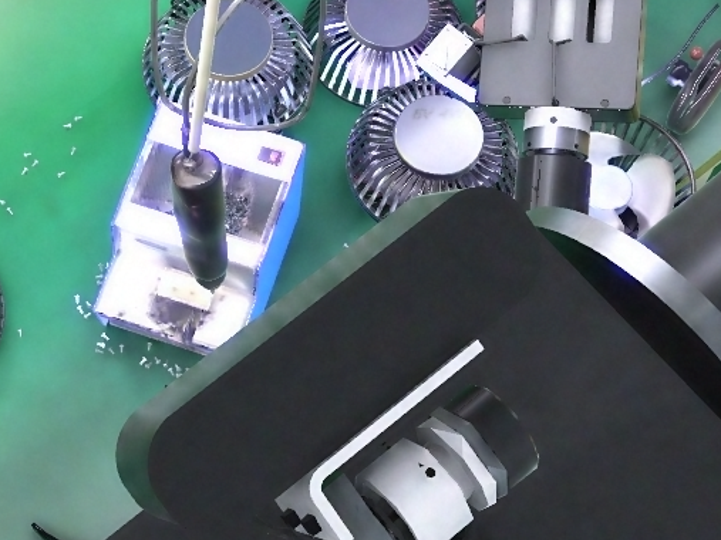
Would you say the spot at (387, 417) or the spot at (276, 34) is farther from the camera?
spot at (276, 34)

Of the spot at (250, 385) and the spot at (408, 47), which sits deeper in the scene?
spot at (408, 47)

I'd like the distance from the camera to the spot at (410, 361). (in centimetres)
65.9

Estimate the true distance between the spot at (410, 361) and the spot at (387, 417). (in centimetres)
2.1

